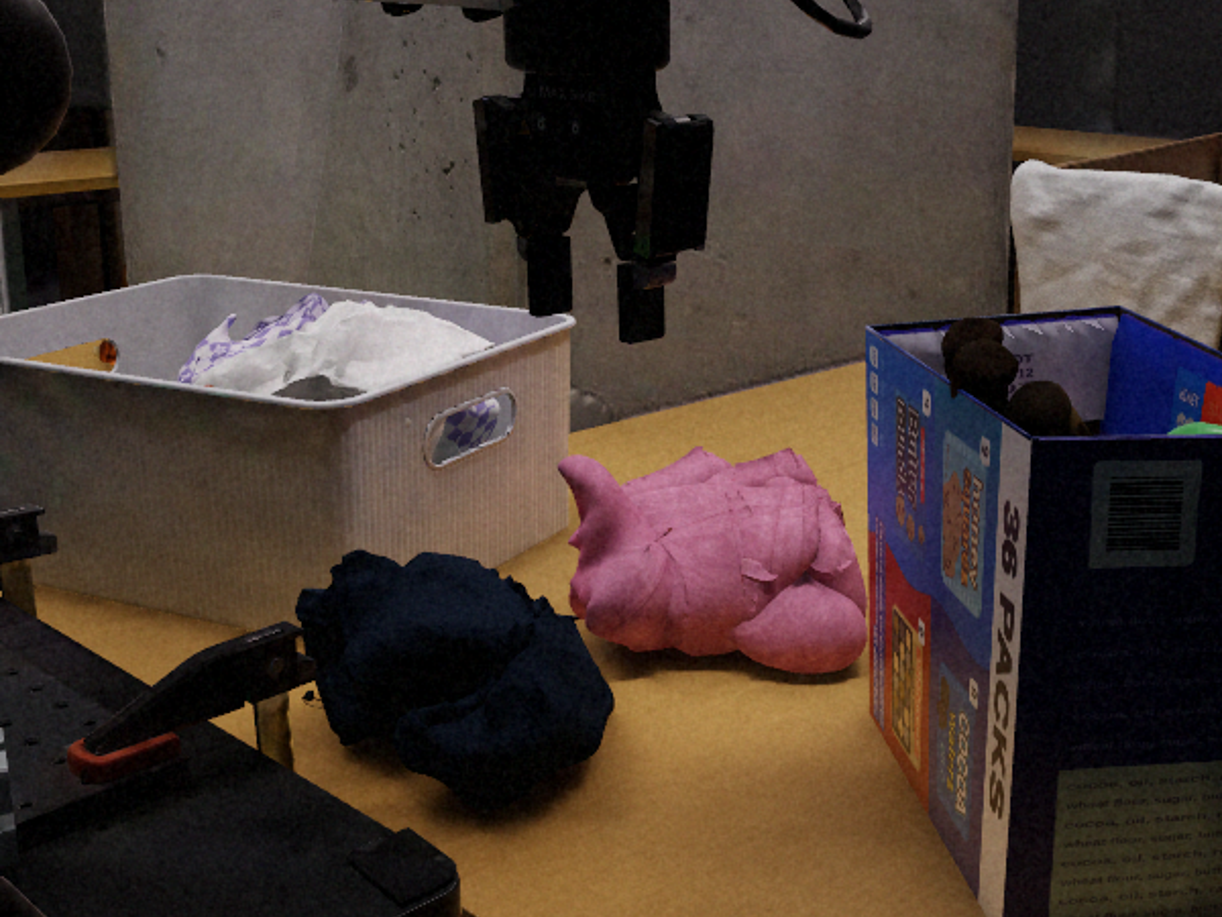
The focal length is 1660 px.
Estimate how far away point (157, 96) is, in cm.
182.5
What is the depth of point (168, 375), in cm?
136.3
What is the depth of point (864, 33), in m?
0.53
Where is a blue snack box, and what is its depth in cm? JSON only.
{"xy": [1076, 752], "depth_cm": 72.0}
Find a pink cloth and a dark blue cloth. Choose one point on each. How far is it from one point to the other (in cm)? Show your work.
Pink cloth: at (701, 557), depth ≈ 101.4 cm
Dark blue cloth: at (461, 632), depth ≈ 86.6 cm
Gap across the image ≈ 12.0 cm
Depth gap = 101.4 - 86.6 = 14.8 cm
Straight-line distance = sqrt(gap across the image^2 + depth gap^2) = sqrt(12.0^2 + 14.8^2) = 19.1 cm
